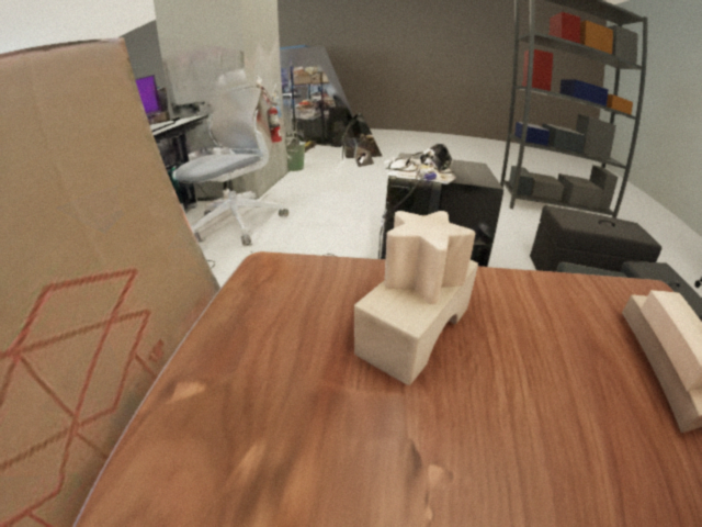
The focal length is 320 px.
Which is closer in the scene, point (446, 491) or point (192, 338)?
point (446, 491)

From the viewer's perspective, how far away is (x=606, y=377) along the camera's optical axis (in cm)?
11.0

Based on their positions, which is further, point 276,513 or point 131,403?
point 131,403

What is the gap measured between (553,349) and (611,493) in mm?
78

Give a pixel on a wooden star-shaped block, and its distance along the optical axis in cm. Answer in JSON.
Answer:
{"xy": [415, 262], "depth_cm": 12.0}

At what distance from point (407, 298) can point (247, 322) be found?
0.083 m

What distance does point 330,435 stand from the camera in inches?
4.03

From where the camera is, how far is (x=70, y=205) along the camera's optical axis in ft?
0.330

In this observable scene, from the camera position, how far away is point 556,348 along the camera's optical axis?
0.427 feet

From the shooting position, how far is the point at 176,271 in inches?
6.57

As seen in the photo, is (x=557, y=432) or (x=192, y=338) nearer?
(x=557, y=432)

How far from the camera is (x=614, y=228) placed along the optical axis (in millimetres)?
1216

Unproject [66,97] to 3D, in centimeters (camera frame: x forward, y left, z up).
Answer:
(9.0, 13.5, 7.9)

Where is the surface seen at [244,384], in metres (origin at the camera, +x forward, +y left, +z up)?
(0.121, 0.045, -0.051)

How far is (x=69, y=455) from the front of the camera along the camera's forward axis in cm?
7.7

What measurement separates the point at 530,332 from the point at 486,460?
7.7 cm

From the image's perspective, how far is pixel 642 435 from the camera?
3.14 inches

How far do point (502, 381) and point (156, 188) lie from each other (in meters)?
0.204
